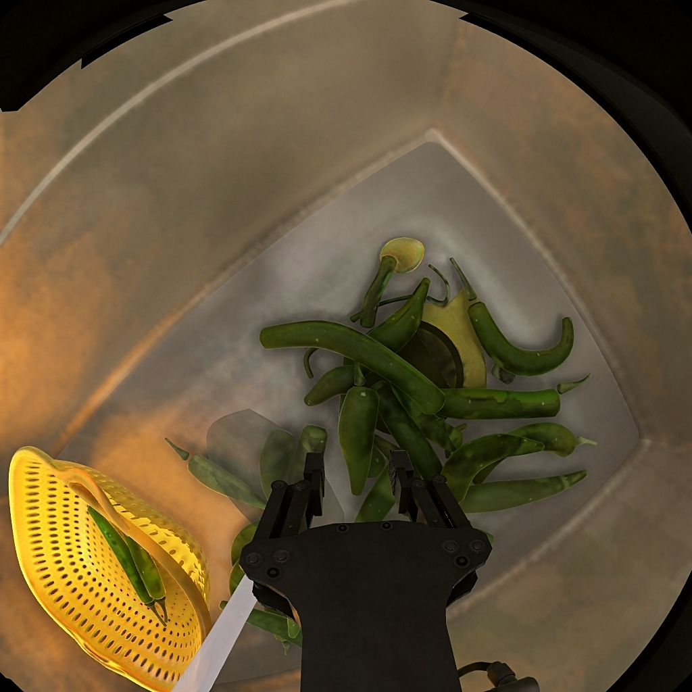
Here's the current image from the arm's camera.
Quick one: depth of the yellow plastic basket near <177, 559>, in cm? Just the number.
16.7

camera to the yellow-green rounded disc near <410, 255> distance pls
Measure in cm. Just the number.
21.9

How far does the yellow plastic basket near <177, 559> sit from the straight green pepper near <457, 403>, in cm? Just the number.
22.0

Tell me the distance between the yellow-green rounded disc near <410, 255> and the little green pepper near <344, 375>. Measure in cm. Just the number.
9.5

Give me the depth of the point at <471, 492>. Measure in cm. Just the number.
20.2

Please determine whether the point at <363, 249> is closer to the camera than the long green pepper near <365, 348>.
Nope

What is the true 3D distance from the point at <363, 249> to the hooked green pepper near <524, 365>, in cm? Just the number.
14.0

Estimate how far from the lens the point at <458, 128> is. Measure in cm. Just the number.
20.5

